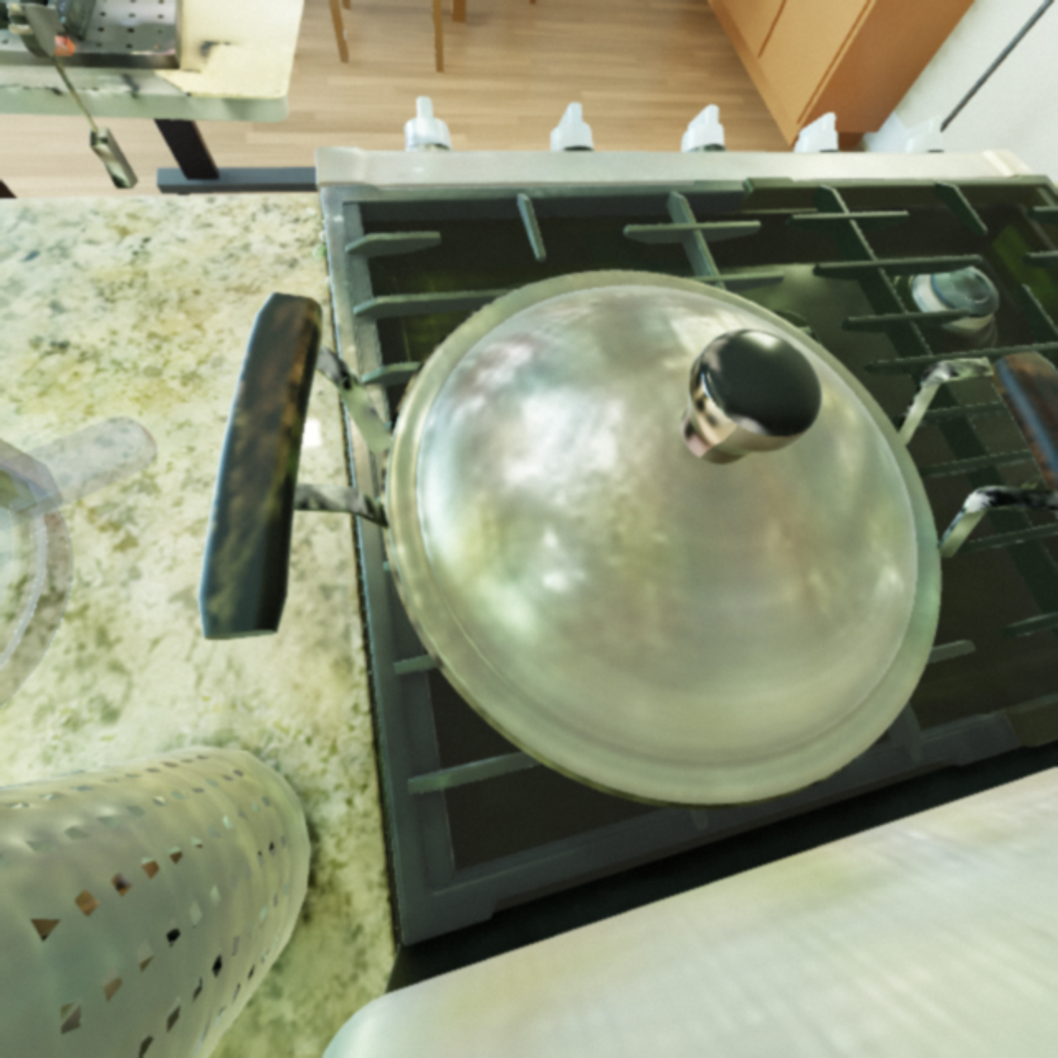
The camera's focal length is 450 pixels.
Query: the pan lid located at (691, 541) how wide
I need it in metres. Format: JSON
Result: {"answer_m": 0.268}
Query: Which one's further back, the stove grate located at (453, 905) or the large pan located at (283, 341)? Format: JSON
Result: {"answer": "stove grate"}
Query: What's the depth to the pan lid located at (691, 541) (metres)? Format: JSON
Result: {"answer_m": 0.174}
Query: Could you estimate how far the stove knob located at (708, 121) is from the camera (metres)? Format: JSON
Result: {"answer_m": 0.451}
